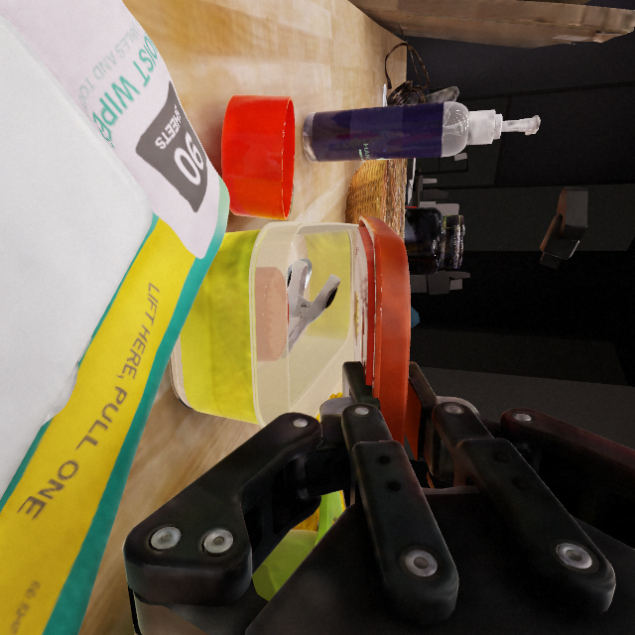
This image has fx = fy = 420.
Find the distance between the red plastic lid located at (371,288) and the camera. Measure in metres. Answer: around 0.145m
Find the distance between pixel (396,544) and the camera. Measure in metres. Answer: around 0.071m
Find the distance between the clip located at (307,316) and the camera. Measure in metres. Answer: around 0.356m
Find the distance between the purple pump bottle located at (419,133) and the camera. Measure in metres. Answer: around 0.379m
